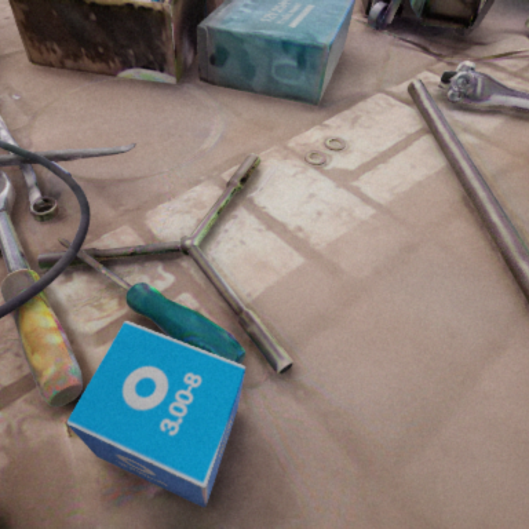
The blue cardboard box @ (166, 409) — how wide is it in reality in meters? Leave out the unit.

0.077

Give me the depth of the blue cardboard box @ (166, 409). (Unit: meters) Leave out the unit.

0.200

how far away is the ratchet @ (53, 383) from the camera in this shot
(Unit: meters) Leave out the unit.

0.250

